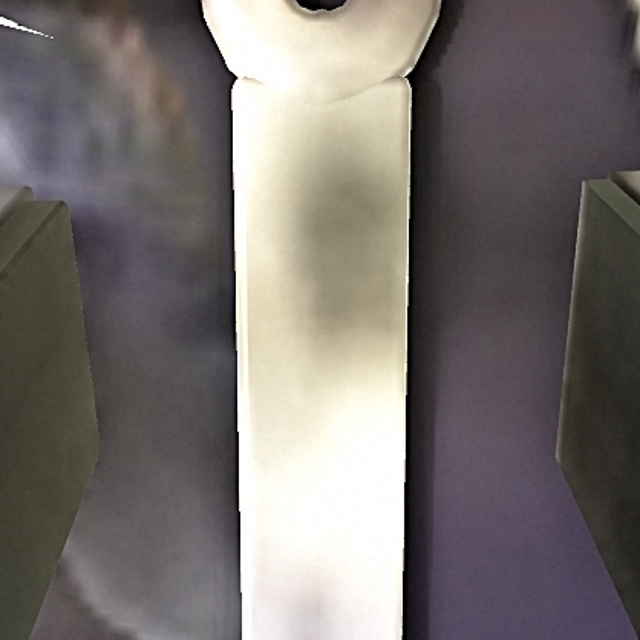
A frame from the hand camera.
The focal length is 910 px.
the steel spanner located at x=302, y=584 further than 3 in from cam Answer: Yes
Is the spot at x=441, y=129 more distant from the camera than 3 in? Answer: Yes
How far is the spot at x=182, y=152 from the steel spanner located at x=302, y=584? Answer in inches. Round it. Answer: 2 in
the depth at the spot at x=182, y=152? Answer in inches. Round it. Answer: 4 in
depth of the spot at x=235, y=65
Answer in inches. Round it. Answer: 4 in
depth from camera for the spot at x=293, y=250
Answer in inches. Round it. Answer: 4 in
